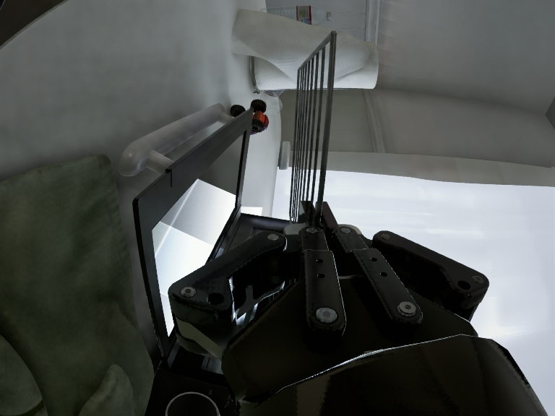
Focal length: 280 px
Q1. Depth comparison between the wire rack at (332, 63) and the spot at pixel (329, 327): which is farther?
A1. wire rack at (332, 63)

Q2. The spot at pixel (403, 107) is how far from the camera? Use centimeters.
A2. 131.3

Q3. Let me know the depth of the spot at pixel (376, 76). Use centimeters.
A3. 54.7

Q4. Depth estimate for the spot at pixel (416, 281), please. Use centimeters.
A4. 11.1

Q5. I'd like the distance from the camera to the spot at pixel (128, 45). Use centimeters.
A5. 18.0

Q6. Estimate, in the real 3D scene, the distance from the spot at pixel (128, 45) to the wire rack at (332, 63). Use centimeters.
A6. 17.4

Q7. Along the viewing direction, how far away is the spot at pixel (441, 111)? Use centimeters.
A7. 127.8

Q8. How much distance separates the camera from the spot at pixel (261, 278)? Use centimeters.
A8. 13.1

